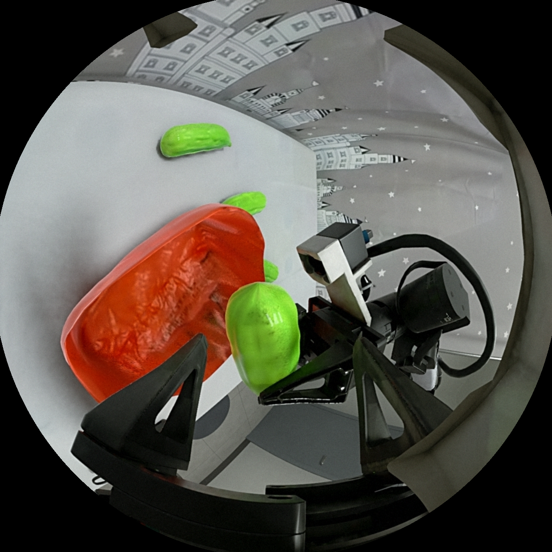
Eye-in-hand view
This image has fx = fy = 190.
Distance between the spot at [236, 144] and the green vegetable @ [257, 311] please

347mm or so.

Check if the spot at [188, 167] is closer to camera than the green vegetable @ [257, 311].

no

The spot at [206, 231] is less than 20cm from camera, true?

no

